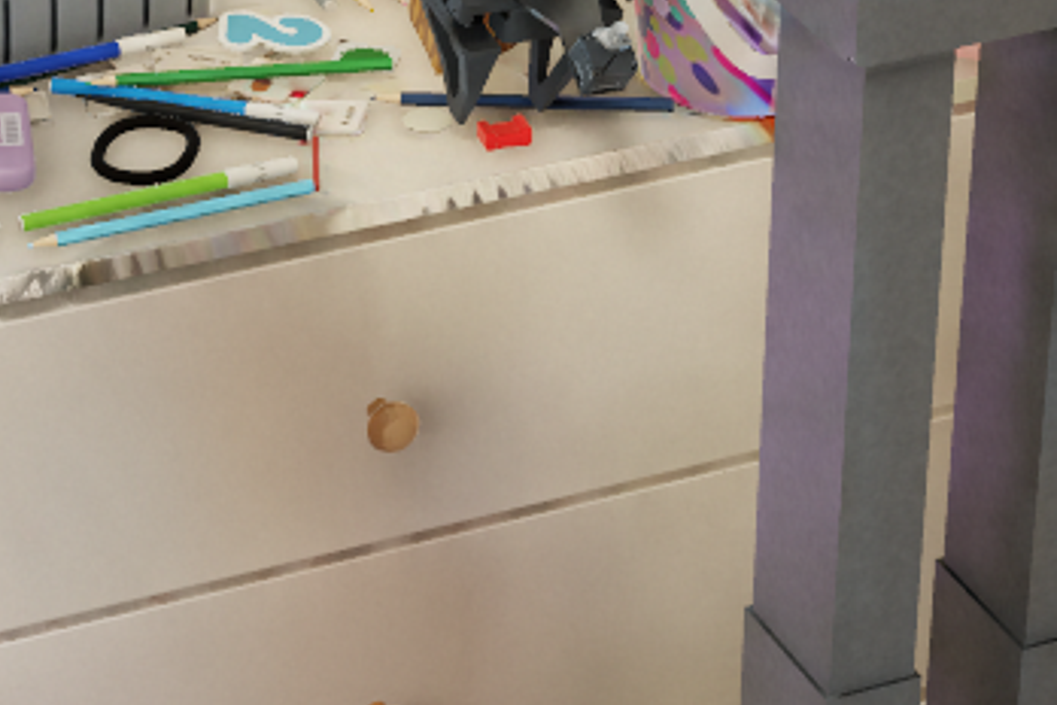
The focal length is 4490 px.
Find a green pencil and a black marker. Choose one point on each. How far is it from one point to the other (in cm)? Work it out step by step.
Green pencil: pixel (314, 71), depth ≈ 246.1 cm
Black marker: pixel (119, 101), depth ≈ 243.1 cm
Offset in the image plane ≈ 10.7 cm
Depth offset = 246.1 - 243.1 = 3.0 cm
Distance = sqrt(offset in the image plane^2 + depth offset^2) = sqrt(10.7^2 + 3.0^2) = 11.1 cm
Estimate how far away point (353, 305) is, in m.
2.376
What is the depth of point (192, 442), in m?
2.376
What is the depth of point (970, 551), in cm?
194.9
